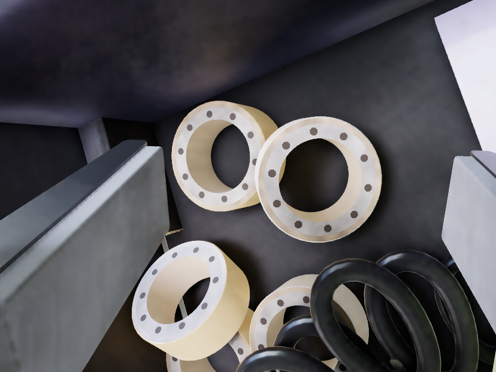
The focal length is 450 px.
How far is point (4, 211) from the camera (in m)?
0.14
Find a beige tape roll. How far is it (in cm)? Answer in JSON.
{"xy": [347, 139], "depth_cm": 14.5}
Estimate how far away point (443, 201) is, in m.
0.16
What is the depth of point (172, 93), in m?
0.17
